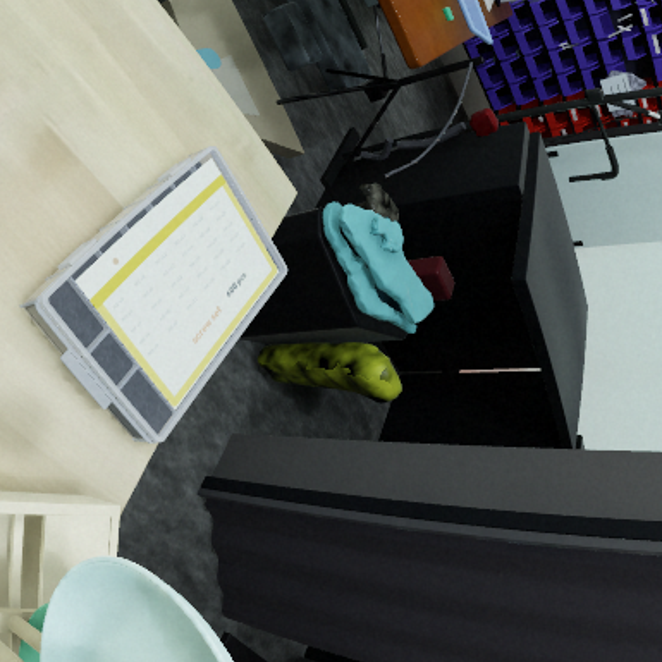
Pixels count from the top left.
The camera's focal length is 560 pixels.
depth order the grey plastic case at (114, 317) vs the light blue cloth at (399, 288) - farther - The light blue cloth
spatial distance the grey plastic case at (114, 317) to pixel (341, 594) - 115.3 cm
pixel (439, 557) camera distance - 111.3 cm
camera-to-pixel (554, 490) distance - 104.3 cm
